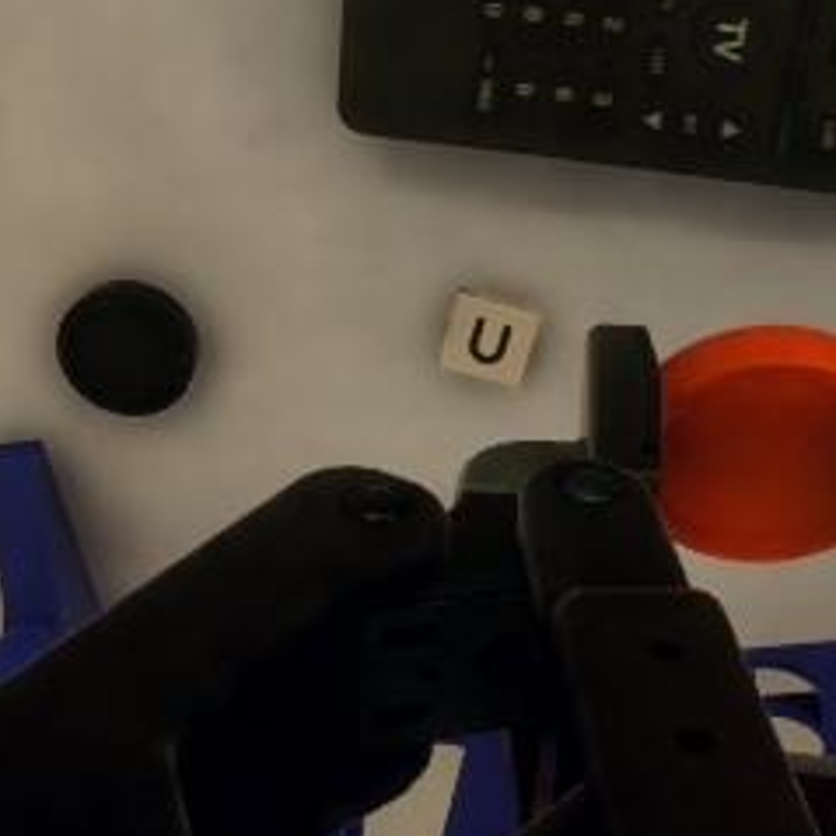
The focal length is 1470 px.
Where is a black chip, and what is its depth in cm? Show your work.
Pixel: (110, 327)
Edge pixels: (78, 297), (179, 398)
Apparent size = √((179 - 78)² + (398 - 297)²) = 143 px
Real size ≈ 3.1 cm
Distance from the camera = focal length · real size / apparent size = 1470 · 3.1 / 143 = 31.9 cm
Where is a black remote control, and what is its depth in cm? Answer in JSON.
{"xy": [543, 8], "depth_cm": 26.9}
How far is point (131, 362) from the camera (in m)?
0.331
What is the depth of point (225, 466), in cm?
34.9
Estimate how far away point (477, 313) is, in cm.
32.0
